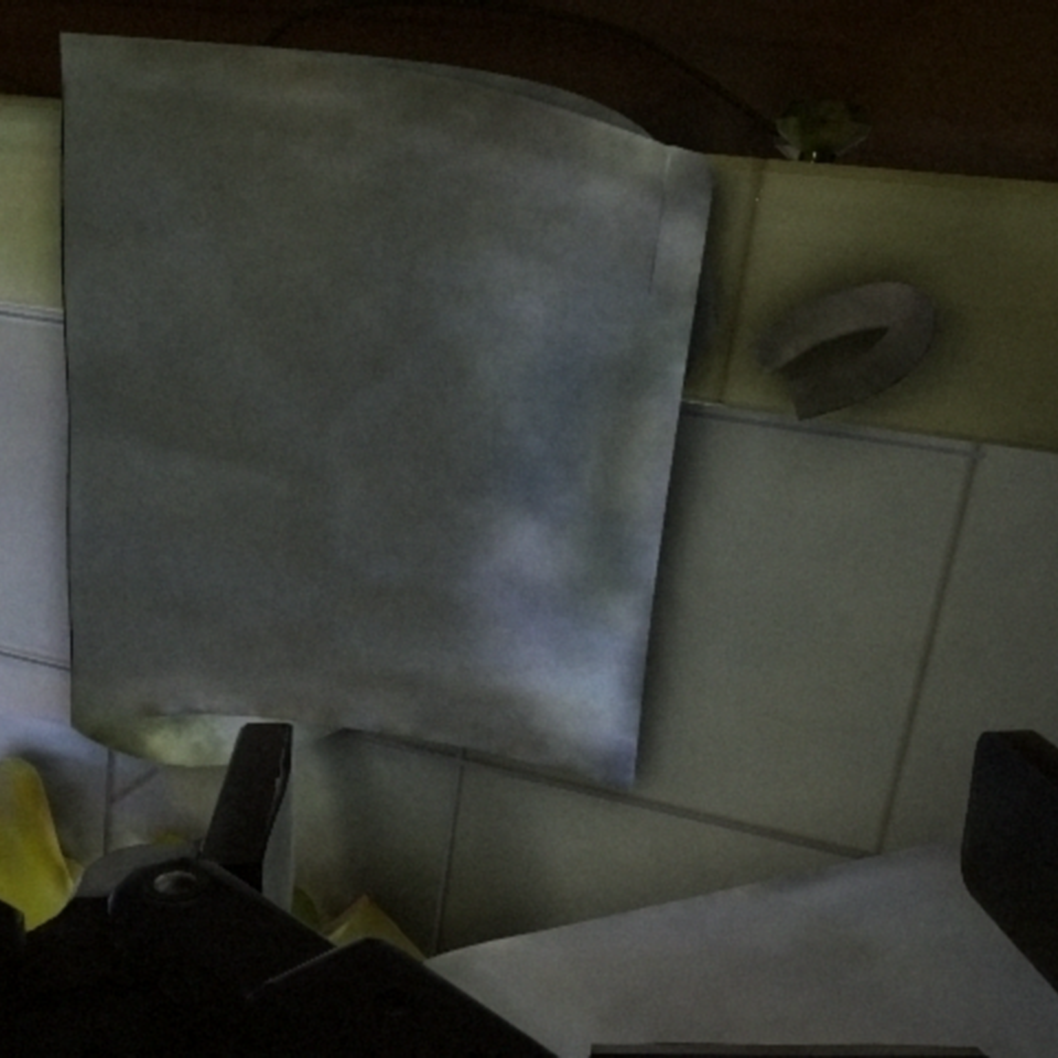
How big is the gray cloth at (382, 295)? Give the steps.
Physical size: about 17.2 cm
Edge pixels: (360, 729), (395, 59)
Size in pixels = sqrt((395 - 360)^2 + (729 - 59)^2) = 671 px
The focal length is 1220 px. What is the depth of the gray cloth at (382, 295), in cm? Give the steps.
Depth = focal length * physical size / size in pixels = 1220 * 17.2 / 671 = 31.3 cm
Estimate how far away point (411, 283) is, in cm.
29.0
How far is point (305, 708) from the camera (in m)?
0.340
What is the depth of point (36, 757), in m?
0.390
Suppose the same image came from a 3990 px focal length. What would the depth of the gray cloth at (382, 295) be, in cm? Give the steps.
Depth = focal length * physical size / size in pixels = 3990 * 17.2 / 671 = 102.3 cm
